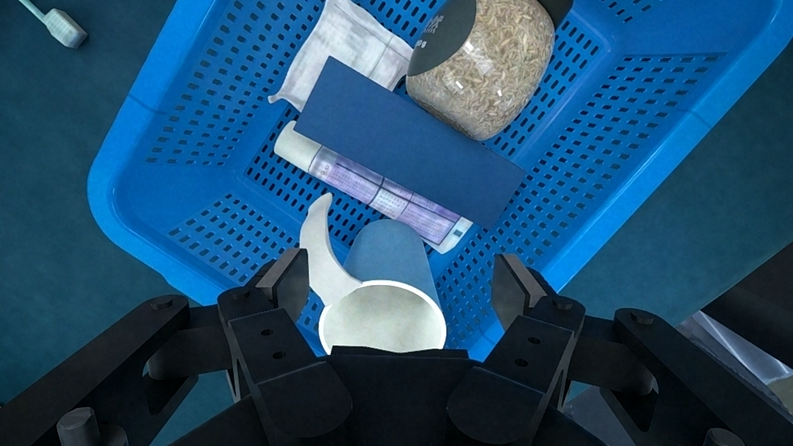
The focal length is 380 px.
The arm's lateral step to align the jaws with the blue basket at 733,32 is 184 mm right.
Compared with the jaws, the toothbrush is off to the left.
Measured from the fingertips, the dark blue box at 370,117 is 145 mm away.
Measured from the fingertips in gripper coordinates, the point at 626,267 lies 200 mm right, 73 mm down and 177 mm forward.
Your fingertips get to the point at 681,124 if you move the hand 153 mm right, 54 mm up and 78 mm forward.
